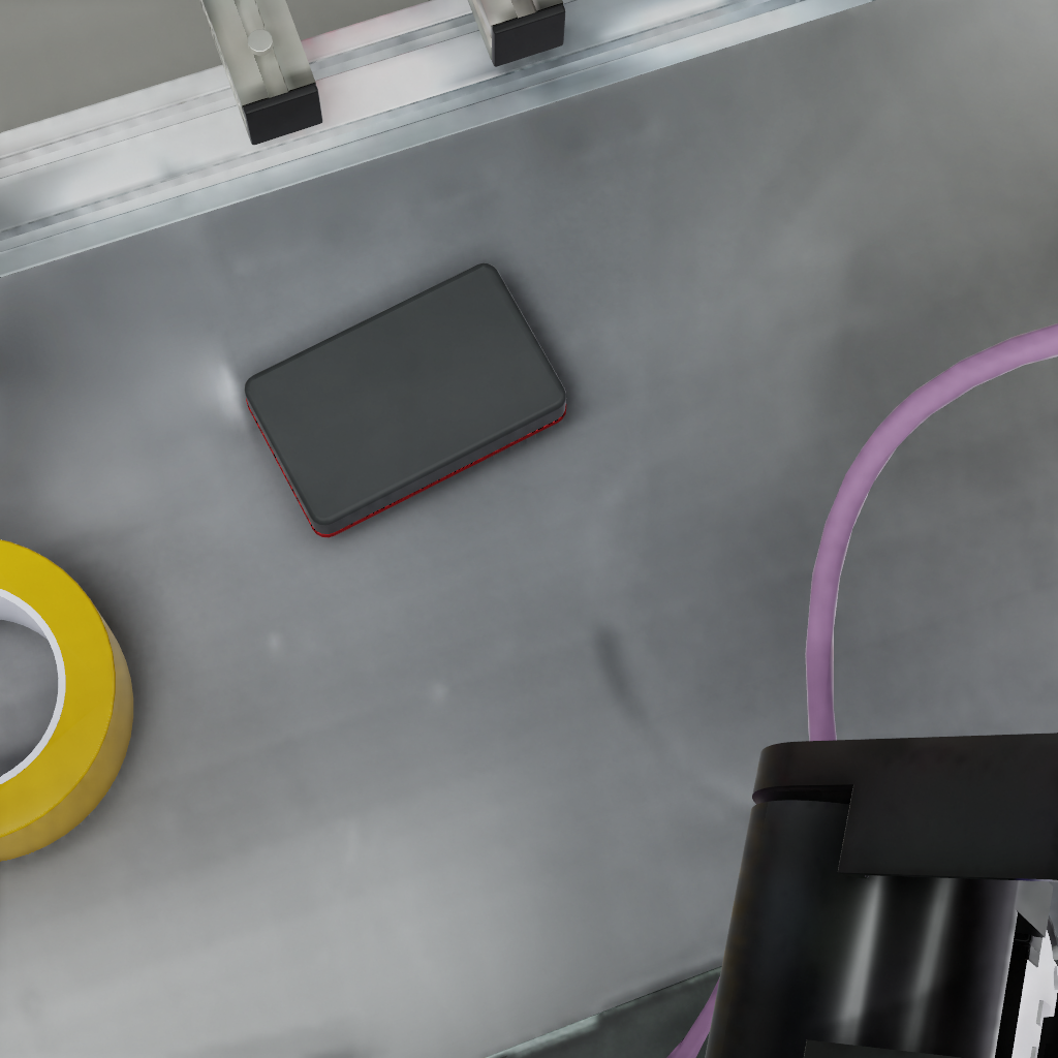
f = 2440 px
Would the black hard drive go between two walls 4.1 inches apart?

Yes.

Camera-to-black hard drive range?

Somewhere near 36.3 inches.

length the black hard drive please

That's around 4.3 inches.

